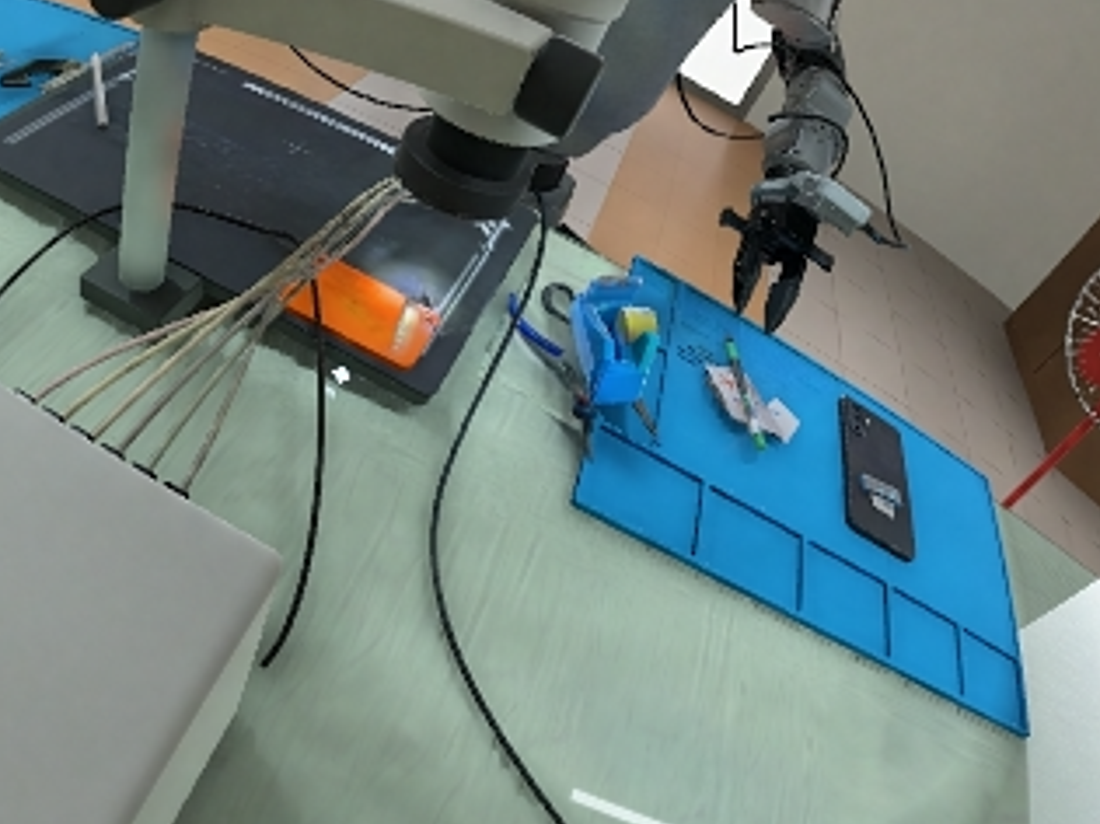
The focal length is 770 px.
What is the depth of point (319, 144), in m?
0.568
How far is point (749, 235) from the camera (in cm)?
56.8
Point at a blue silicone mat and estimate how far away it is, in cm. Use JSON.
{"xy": [794, 532], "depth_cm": 50.4}
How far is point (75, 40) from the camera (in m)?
0.598
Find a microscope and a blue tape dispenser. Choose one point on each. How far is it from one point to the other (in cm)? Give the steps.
Microscope: pixel (525, 43), depth ≈ 29.3 cm
Blue tape dispenser: pixel (616, 378), depth ≈ 48.6 cm
Gap across the image ≈ 14.9 cm
Depth gap = 48.6 - 29.3 = 19.3 cm
Total distance = sqrt(gap across the image^2 + depth gap^2) = sqrt(14.9^2 + 19.3^2) = 24.4 cm
